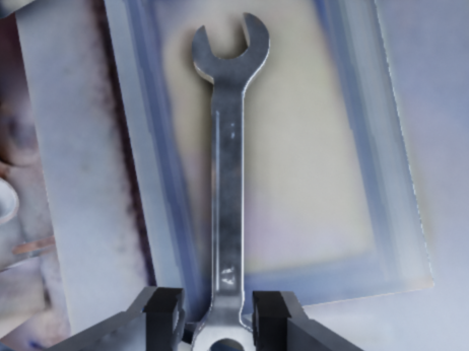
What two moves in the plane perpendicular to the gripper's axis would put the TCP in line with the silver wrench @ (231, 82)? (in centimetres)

Right 0.5 cm / up 9.5 cm

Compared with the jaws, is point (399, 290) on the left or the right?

Right

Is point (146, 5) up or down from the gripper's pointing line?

Up

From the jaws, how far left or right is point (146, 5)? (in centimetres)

Left 4.0 cm

